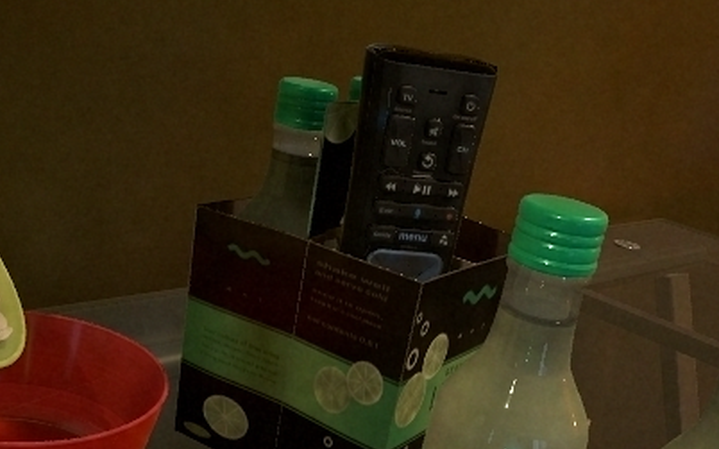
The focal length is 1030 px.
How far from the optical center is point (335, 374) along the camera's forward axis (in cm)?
41.7

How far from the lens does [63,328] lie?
1.478 feet

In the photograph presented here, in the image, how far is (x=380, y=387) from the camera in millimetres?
405

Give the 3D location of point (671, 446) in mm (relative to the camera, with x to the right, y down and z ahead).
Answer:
(87, 62, 290)

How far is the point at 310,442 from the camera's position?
0.430 meters

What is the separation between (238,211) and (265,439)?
0.102 metres

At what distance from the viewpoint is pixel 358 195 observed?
0.406 meters

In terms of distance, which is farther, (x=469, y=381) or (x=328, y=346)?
(x=328, y=346)

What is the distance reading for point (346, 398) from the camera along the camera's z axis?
16.34 inches

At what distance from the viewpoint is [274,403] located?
439mm

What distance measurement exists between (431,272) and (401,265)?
0.045 ft

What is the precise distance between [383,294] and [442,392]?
0.293ft

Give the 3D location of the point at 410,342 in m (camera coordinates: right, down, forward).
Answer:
(0.020, 0.045, 0.396)

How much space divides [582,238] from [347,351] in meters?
0.146

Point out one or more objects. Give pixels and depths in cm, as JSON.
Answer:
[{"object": "black remote", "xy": [426, 136], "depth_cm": 40.3}]

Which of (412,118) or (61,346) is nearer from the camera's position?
(412,118)

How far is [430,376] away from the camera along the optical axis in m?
0.423

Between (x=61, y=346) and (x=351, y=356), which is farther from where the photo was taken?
(x=61, y=346)
